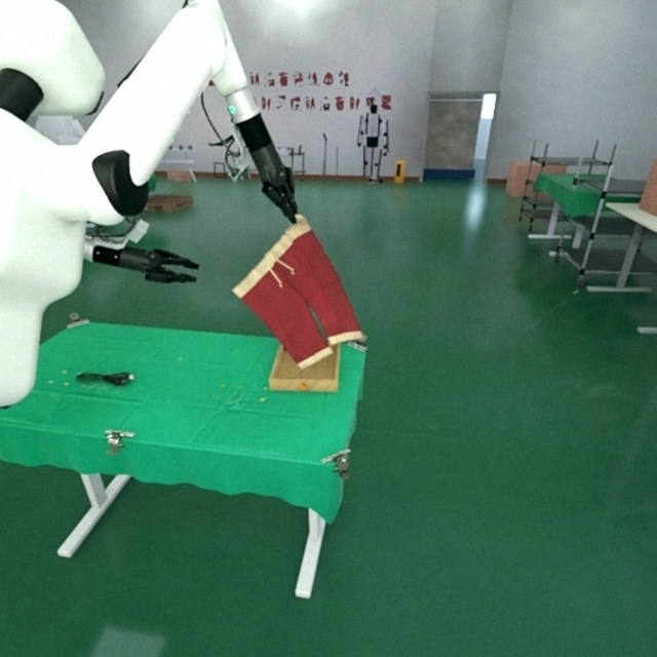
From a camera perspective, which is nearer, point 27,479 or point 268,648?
point 268,648

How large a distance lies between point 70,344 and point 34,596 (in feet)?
2.78

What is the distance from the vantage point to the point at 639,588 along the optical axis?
148.4 cm

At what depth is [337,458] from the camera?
3.445 ft

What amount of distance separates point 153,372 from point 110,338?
0.33 m

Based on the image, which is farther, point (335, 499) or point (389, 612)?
point (389, 612)

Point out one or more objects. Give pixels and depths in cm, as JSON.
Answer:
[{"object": "short trousers", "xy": [290, 318], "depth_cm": 125.2}]

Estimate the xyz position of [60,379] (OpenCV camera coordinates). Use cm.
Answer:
(-84.2, 15.9, 138.0)

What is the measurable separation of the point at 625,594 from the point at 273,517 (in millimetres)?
1246

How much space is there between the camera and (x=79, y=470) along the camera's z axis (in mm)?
1230

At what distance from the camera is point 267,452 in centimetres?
109.3

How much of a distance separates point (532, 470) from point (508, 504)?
0.25 m

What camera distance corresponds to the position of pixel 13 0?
2.188 ft

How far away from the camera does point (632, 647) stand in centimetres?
132.7

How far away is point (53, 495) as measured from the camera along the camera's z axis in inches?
72.60

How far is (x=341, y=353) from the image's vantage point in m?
1.51

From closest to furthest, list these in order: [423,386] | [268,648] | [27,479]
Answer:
1. [268,648]
2. [27,479]
3. [423,386]

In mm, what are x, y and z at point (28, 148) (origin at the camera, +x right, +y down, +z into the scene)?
(-387, -232, 567)
